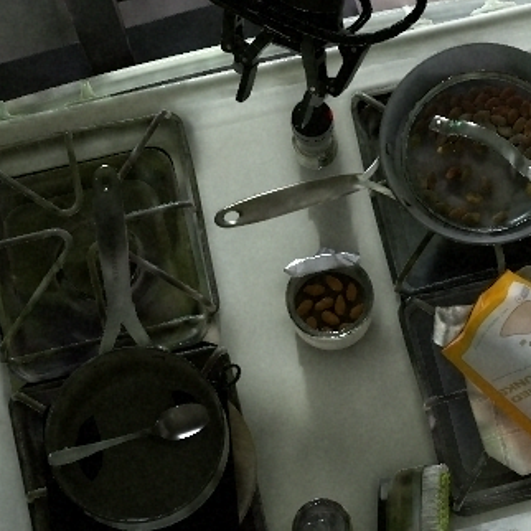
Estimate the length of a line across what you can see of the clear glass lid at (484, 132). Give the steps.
Physical size ~ 16.5 cm
Edge pixels: (484, 71), (484, 232)
Size in the image = 232 - 71 = 161 px
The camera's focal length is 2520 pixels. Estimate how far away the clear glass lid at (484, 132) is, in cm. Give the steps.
Distance from the camera = focal length * physical size / size in the image = 2520 * 16.5 / 161 = 258.3 cm
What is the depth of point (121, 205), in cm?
234.8
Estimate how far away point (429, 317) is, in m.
2.52
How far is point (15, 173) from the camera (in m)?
2.52
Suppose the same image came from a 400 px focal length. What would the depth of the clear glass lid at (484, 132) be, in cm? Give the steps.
Distance from the camera = focal length * physical size / size in the image = 400 * 16.5 / 161 = 41.0 cm
